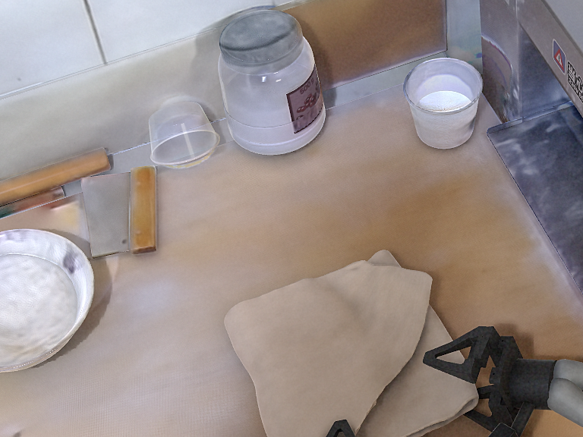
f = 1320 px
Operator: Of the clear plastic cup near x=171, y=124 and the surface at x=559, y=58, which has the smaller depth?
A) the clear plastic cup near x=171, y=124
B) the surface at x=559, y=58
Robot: B)
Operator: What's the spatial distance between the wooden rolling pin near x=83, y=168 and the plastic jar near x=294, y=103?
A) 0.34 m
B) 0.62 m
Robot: A)
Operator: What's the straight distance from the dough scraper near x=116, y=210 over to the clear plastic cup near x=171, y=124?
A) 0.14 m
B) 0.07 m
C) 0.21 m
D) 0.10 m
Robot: A)
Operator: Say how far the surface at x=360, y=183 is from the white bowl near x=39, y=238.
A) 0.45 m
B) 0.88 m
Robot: A)
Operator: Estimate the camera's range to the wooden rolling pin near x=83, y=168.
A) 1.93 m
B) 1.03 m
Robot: A)
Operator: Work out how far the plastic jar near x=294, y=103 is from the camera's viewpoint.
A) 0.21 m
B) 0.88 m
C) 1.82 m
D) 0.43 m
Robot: C)
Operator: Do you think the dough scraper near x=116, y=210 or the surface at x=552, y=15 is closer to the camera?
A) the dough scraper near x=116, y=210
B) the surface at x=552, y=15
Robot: B)
